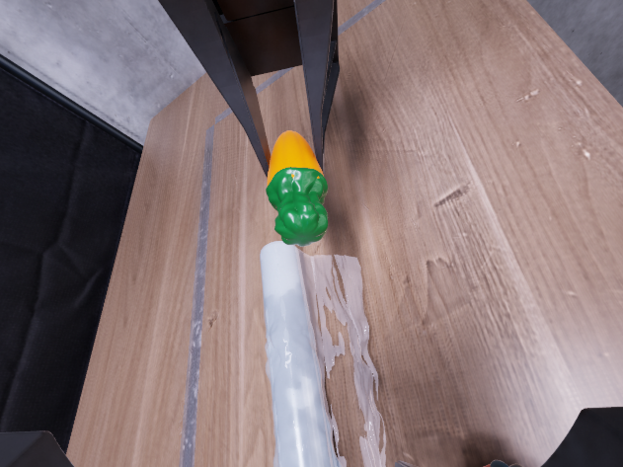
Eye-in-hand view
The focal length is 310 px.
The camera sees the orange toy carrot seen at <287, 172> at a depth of 19.0 centimetres.
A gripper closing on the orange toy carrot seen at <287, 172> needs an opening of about 4.0 centimetres.
